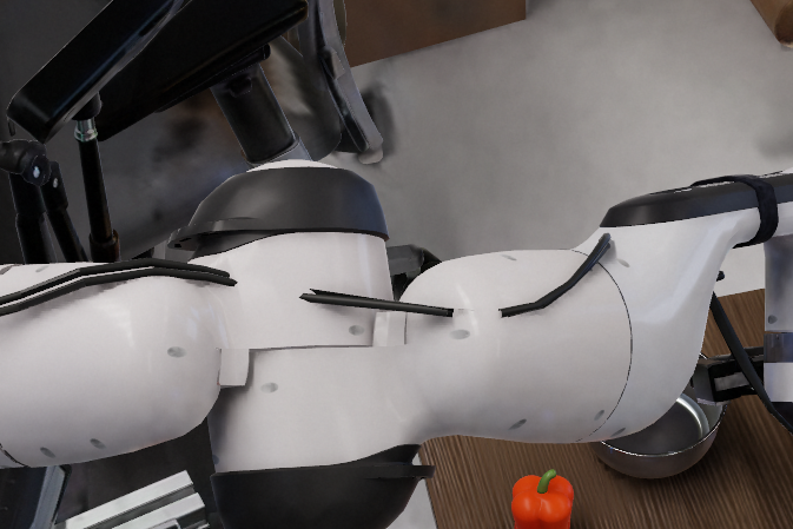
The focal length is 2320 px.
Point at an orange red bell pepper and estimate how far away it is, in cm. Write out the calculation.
Pixel: (554, 497)
Edge pixels: (512, 498), (573, 498)
Size in pixels = 573 - 512 = 61 px
Actual size ≈ 4.6 cm
Depth = focal length × actual size / size in pixels = 2320 × 4.6 / 61 = 175.0 cm
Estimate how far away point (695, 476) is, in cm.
177.7
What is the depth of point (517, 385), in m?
1.24
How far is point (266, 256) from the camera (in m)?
1.25
